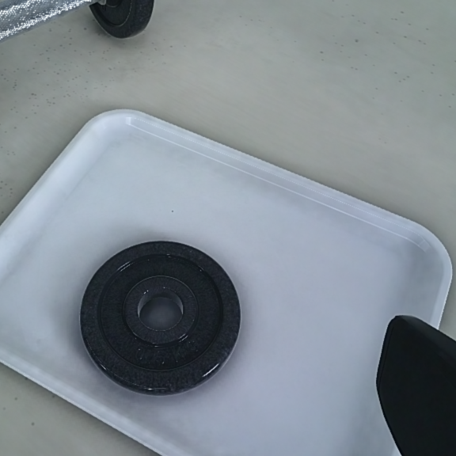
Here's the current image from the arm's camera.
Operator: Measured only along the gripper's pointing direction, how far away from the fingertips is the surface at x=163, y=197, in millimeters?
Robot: 230
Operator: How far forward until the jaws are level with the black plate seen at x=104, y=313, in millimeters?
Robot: 151
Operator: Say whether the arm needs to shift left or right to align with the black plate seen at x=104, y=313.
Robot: left
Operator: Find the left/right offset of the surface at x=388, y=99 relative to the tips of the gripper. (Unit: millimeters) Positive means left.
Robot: -169
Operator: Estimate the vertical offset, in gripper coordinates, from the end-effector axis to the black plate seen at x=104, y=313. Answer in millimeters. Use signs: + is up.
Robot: -83
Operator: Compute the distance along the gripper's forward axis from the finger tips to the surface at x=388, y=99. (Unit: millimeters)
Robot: 312
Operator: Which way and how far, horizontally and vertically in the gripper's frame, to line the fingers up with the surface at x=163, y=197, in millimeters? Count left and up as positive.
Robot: [8, -40]
